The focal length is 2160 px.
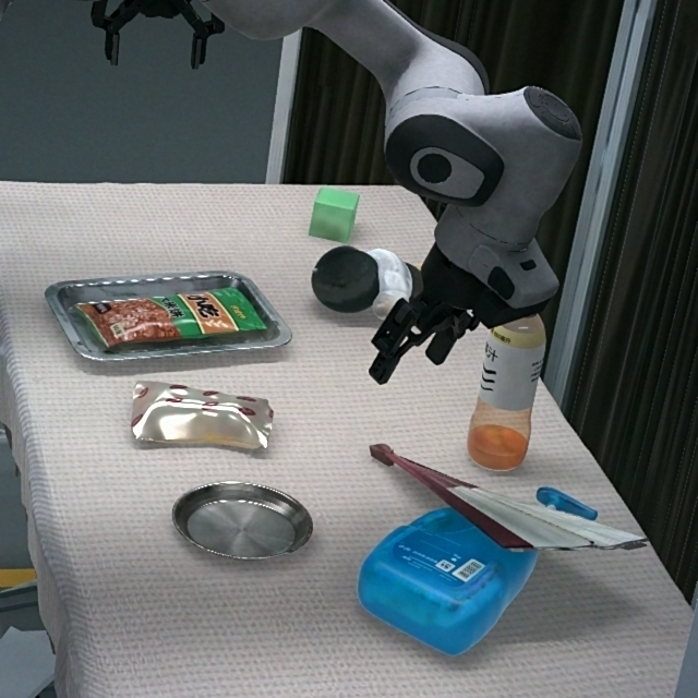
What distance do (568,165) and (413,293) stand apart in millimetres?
641

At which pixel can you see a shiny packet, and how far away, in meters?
(177, 411), 2.317 meters

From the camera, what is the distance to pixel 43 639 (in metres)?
3.074

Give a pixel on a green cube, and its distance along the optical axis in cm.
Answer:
(332, 216), 280.4 cm

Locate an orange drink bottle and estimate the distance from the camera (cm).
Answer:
(508, 373), 230.1 cm

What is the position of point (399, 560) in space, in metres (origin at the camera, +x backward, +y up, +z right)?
(-2.070, -0.203, 0.049)

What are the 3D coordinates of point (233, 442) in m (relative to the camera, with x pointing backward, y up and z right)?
(-2.323, -0.100, -0.124)

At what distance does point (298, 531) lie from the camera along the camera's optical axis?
219.7 cm

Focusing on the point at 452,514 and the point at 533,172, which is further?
the point at 452,514

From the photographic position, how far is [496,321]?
81.35 inches

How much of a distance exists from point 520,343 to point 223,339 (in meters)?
0.415

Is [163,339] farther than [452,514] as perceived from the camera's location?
Yes

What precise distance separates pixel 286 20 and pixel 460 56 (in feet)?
0.754

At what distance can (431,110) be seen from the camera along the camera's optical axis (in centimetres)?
199.4

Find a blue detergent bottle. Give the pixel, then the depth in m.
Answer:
(431, 570), 2.061 m

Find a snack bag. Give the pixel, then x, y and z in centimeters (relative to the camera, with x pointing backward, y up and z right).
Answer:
(214, 309), at (-254.2, 4.7, -15.9)

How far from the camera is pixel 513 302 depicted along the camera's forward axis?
6.752 feet

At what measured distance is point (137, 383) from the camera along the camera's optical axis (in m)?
2.375

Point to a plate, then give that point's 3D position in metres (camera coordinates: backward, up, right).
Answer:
[233, 519], at (-2.205, -0.175, -0.118)

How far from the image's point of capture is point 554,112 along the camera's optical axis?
201.2cm

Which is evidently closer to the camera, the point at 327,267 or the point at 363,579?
the point at 363,579

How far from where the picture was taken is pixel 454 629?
2023mm

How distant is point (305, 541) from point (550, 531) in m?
0.245
